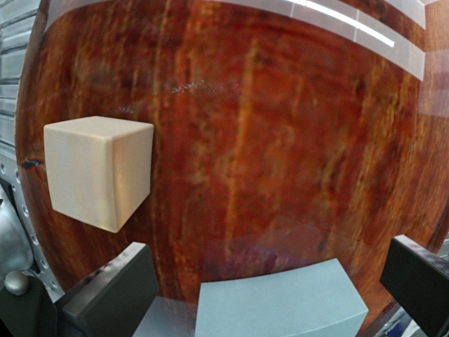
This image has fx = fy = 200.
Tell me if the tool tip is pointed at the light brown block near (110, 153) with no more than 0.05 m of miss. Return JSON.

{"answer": false}

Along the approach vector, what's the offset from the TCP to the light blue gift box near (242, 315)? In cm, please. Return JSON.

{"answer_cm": 6.2}

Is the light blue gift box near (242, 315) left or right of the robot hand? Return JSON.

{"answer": "left"}

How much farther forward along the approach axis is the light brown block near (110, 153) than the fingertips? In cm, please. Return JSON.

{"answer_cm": 1.7}

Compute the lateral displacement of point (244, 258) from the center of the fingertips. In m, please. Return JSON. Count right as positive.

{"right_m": -0.014}

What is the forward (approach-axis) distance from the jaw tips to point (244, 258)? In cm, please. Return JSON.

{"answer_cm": 10.2}

